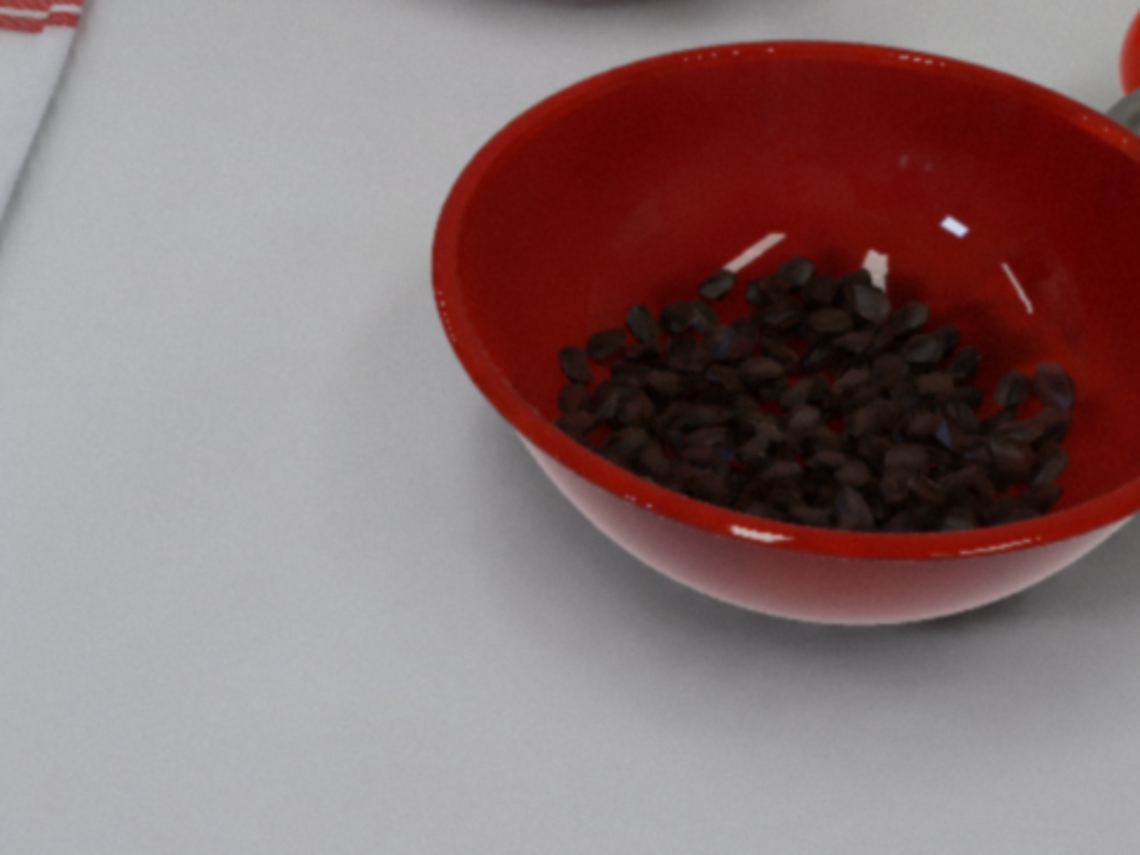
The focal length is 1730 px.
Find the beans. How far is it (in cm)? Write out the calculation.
Location: (867, 501)
Edges: (586, 345), (1062, 447)
Size in the image = √((1062 − 586)² + (447 − 345)²) = 487 px
Physical size ≈ 10.3 cm
Depth = focal length × physical size / size in the image = 1730 × 10.3 / 487 = 36.6 cm
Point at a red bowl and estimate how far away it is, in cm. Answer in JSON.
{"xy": [1017, 202], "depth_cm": 39.3}
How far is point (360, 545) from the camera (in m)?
0.353
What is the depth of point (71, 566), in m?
0.347
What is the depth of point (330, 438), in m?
0.377
